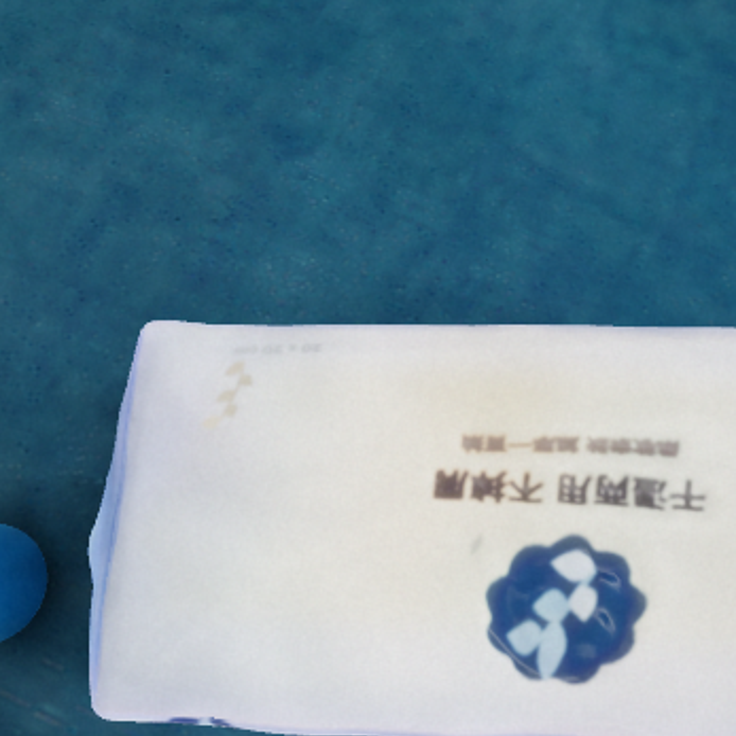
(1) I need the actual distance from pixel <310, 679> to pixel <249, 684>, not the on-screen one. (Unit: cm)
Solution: 1.4 centimeters
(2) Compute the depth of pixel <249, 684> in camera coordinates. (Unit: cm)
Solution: 17.9 centimeters
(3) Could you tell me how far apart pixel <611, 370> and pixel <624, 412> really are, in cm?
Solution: 1.0 centimeters
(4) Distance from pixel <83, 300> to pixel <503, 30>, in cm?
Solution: 18.6 centimeters
